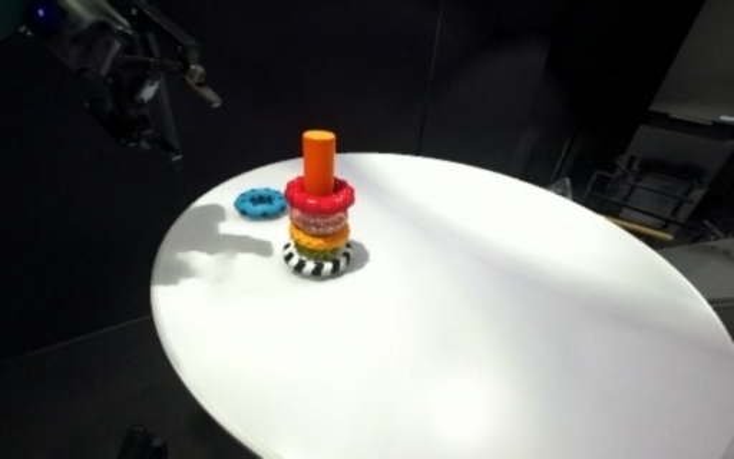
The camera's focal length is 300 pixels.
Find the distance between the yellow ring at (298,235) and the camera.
41 cm
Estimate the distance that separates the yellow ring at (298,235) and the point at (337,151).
151 cm
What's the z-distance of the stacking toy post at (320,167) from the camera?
38 cm
